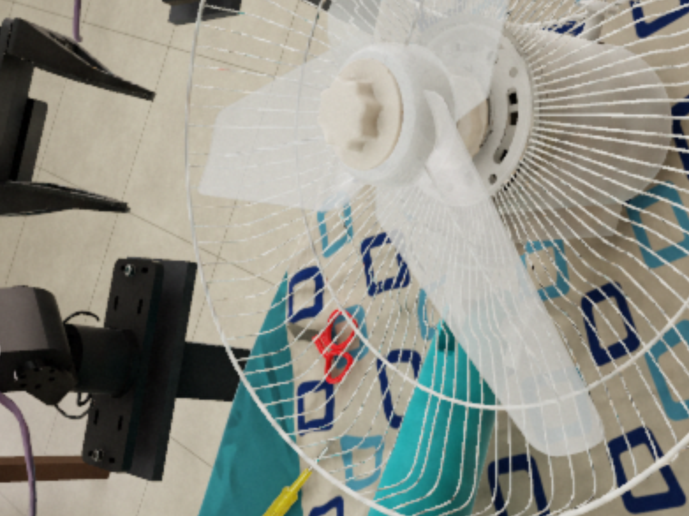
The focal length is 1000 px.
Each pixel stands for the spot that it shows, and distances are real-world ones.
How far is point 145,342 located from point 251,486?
17.8 centimetres

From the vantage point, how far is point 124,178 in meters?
2.44

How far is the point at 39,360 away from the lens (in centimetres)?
86.0

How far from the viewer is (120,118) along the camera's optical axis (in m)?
2.48

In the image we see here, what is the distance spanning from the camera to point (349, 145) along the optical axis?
1.670 ft

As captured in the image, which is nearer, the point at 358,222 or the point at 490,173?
the point at 490,173

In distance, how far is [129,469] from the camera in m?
0.95

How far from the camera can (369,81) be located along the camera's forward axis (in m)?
0.51

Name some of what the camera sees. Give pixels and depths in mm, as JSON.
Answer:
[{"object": "white blade cap", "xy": [362, 145], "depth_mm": 513}]

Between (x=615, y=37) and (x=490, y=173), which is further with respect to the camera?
(x=615, y=37)

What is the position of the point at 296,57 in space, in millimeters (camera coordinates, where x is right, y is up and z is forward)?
(-97, 415, 2080)

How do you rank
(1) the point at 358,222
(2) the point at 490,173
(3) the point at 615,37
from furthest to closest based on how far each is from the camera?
(1) the point at 358,222, (3) the point at 615,37, (2) the point at 490,173

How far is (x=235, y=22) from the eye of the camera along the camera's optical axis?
2.23 metres

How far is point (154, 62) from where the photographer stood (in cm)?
242.3

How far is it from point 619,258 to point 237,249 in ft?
4.98

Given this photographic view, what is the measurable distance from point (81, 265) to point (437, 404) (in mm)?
2042

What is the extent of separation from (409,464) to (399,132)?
0.22m

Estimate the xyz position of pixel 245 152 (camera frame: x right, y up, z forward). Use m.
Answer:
(-0.063, 0.068, 0.651)
